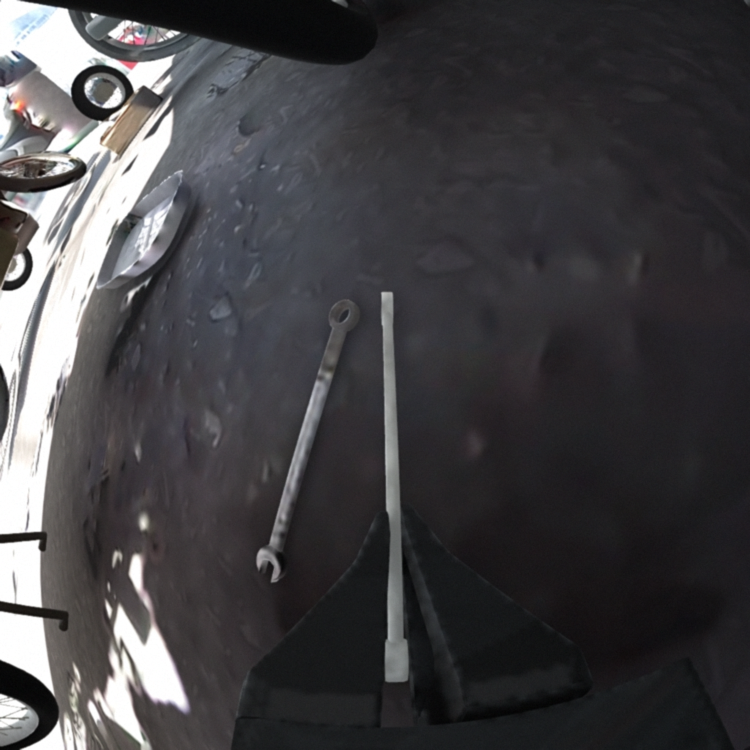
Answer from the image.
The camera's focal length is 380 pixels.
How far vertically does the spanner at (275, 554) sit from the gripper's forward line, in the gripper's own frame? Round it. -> Down 3 inches
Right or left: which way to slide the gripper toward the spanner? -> Left
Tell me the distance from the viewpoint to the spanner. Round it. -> Around 7 inches
